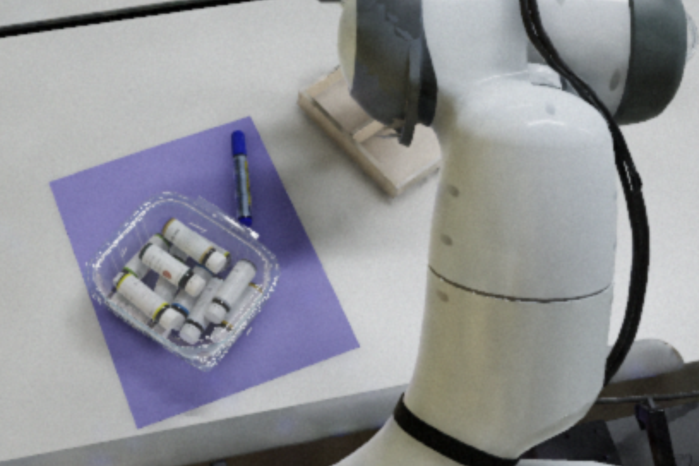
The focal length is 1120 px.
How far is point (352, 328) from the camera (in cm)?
124.4
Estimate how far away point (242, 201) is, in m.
1.307
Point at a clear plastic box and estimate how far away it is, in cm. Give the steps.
Pixel: (227, 281)
Edges: (118, 225), (251, 320)
Span in pixels = √((251 − 118)² + (320 − 225)²) = 163 px
Actual span ≈ 18.5 cm
Distance = focal length × actual span ÷ span in pixels = 1120 × 18.5 ÷ 163 = 127.1 cm
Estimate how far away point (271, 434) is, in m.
1.188
